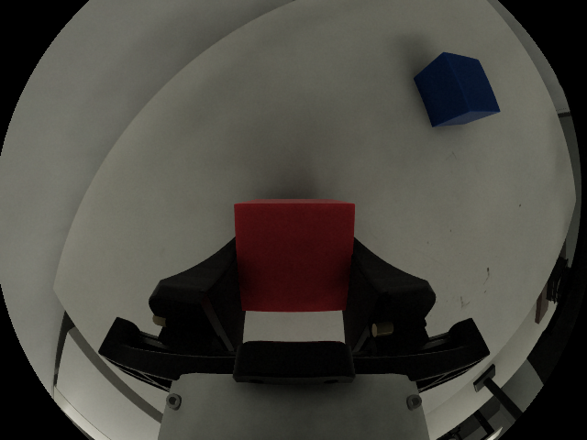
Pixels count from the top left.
Question: I'm trying to figure out if the spot at pixel (164, 150) or the red cube at (308, 263) is closer to the camera. Which?
Answer: The red cube at (308, 263)

Question: I'm trying to figure out if the blue cube at (461, 88) or the spot at pixel (449, 230) is closer to the camera. Which?
Answer: The blue cube at (461, 88)

Question: I'm trying to figure out if the spot at pixel (282, 307) or the spot at pixel (394, 252) is closer to the camera. Which?
Answer: The spot at pixel (282, 307)

Question: What is the distance between the red cube at (308, 263) and the blue cube at (461, 88), measured point to point? Measure in centimetres.
Answer: 15.8 cm

Question: What's the distance to the spot at pixel (209, 159) from the camera position? Measure in centimetres.
Answer: 14.5 cm

Question: The spot at pixel (202, 76): more than 8 cm from the lens or not?
Answer: Yes

Question: Guess how far the spot at pixel (252, 7) is from the lens. Measure in centimetres.
Answer: 11.1 cm

Question: Distance of the spot at pixel (164, 150) relative to the spot at pixel (252, 7)? Measure in centimetres.
Answer: 15.2 cm

